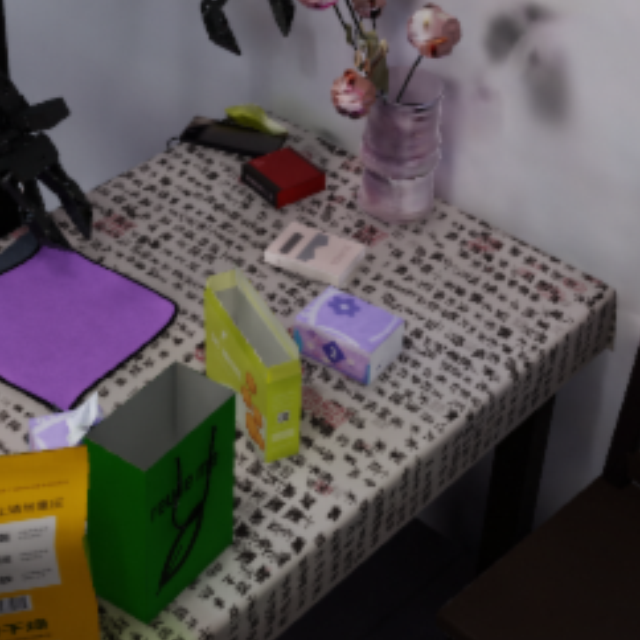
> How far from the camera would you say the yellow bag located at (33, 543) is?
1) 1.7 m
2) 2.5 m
1)
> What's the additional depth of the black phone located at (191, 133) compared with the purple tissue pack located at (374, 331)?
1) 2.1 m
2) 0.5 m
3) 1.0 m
2)
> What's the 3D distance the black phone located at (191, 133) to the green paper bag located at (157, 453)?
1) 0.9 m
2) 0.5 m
1)
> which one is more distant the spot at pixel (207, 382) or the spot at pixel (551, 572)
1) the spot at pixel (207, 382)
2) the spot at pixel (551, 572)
2)
